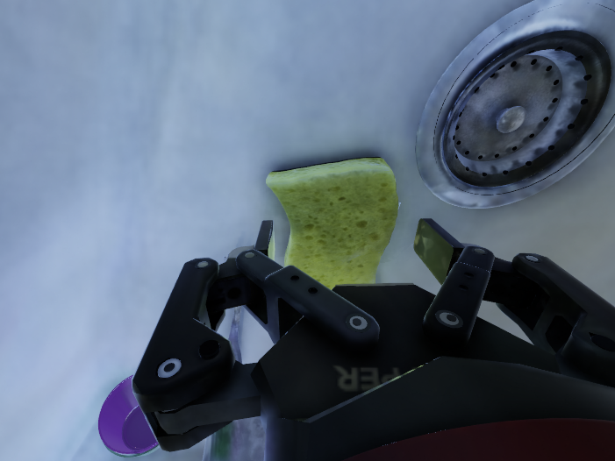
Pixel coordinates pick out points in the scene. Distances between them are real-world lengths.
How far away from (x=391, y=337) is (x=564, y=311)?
0.215 ft

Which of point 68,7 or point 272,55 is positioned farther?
point 272,55

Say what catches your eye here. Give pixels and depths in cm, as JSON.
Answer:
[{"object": "sink drain strainer", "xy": [500, 116], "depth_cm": 16.4}]

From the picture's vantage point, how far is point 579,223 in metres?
0.199

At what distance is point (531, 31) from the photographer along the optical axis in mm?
134

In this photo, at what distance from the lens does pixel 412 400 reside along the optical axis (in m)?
0.039

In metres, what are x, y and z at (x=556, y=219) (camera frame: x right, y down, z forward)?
(0.178, -0.007, 0.197)

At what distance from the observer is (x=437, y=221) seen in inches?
7.82

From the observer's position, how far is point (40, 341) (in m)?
0.151

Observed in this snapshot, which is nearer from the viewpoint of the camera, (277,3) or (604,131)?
(277,3)

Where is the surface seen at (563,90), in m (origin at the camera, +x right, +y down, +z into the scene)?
(0.150, -0.082, 0.163)

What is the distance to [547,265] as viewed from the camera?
0.109 meters

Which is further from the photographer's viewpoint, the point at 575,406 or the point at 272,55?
the point at 272,55

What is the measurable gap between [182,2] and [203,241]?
0.138m

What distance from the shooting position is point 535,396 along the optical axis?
0.130 feet

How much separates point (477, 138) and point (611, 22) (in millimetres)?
69

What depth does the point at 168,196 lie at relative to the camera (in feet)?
0.582

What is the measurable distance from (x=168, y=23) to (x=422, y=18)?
116mm
